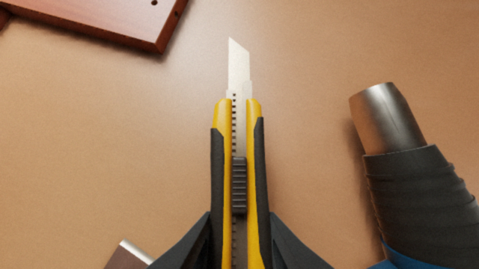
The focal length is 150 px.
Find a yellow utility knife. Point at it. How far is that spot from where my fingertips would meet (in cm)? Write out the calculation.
Where the fingertips would meet: at (239, 219), depth ≈ 10.0 cm
Yellow utility knife: at (240, 181), depth ≈ 9.3 cm
Ahead = object depth - fingertip depth = 9.3 - 10.0 = -0.7 cm
Right of the fingertips ≈ 0.0 cm
Down from the fingertips ≈ -2.7 cm
Straight-line distance = √(ahead² + right² + down²) = √((-0.7)² + 0.0² + (-2.7)²) = 2.8 cm
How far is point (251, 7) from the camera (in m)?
0.203
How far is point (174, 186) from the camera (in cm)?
15.6
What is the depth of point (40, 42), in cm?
19.3
